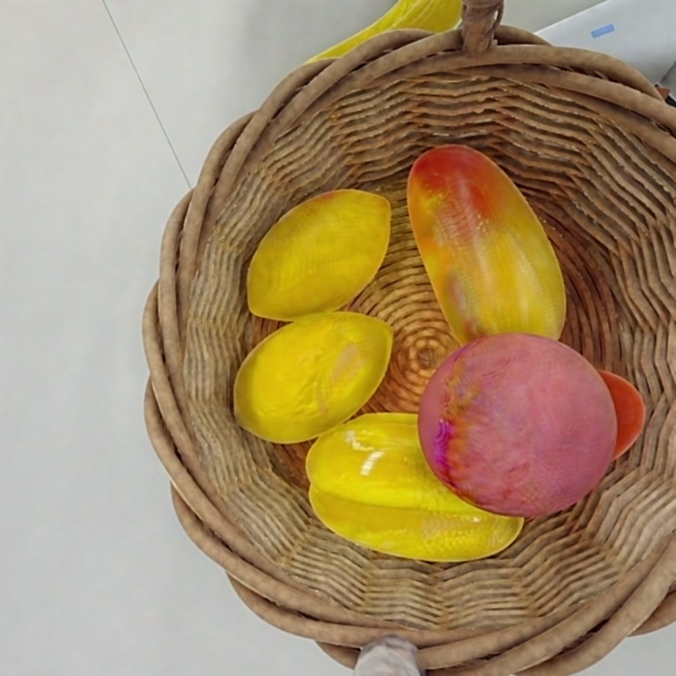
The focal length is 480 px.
Prompt: Length of the straight line joining the yellow lemon near (334, 249) and point (574, 123)?
(A) 0.099 meters (B) 0.043 meters (C) 0.149 meters (D) 0.065 meters
Response: A

Prompt: The pink peach near (529, 461) or the yellow lemon near (334, 249): which one is farther away from the camera?
(A) the pink peach (B) the yellow lemon
Response: B

Prompt: What's the camera's distance to point (483, 289)?
(A) 0.181 meters (B) 0.091 meters (C) 0.023 meters (D) 0.046 meters
Response: A

Prompt: Looking at this photo, what's the depth of point (574, 123)?
(A) 0.094 meters (B) 0.171 meters
Response: B

Prompt: For point (227, 113) and point (363, 391), which is farther from the camera?
(A) point (363, 391) (B) point (227, 113)
Response: B

Prompt: what depth is the mango near (503, 259) at
(A) 0.179 meters (B) 0.093 meters
Response: A

Prompt: Calculate the distance from the mango near (503, 259) to the pink peach near (529, 461).
(A) 0.409 meters (B) 0.236 meters (C) 0.079 meters (D) 0.136 meters
Response: C

Prompt: What's the camera's distance to point (184, 569)?
(A) 0.764 meters (B) 0.534 meters (C) 0.373 meters (D) 0.261 meters
Response: D

